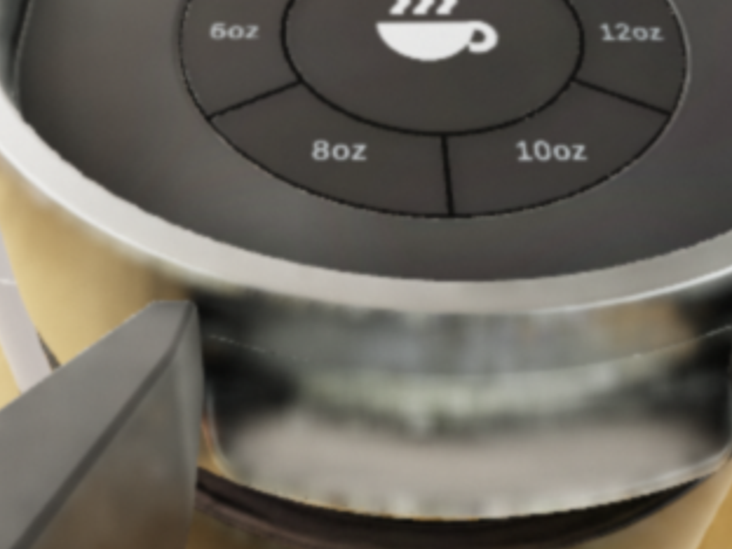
<question>is the surface at (449,12) further away than 240 mm from cam</question>
<answer>No.</answer>
<question>Tell me the distance from the viewpoint to the surface at (378,10). Answer in mm.</question>
<answer>151</answer>
<question>What's farther from the viewpoint: the surface at (444,177) or the surface at (667,10)?</question>
<answer>surface at (667,10)</answer>
<question>Can you tell me which is farther away, the surface at (34,73) or the surface at (242,301)?</question>
<answer>surface at (34,73)</answer>
<question>What distance separates the surface at (475,69) from the camera in mm?</question>
<answer>143</answer>
<question>Determine the distance from the surface at (444,177) to the surface at (242,301). Answer in mm.</question>
<answer>36</answer>
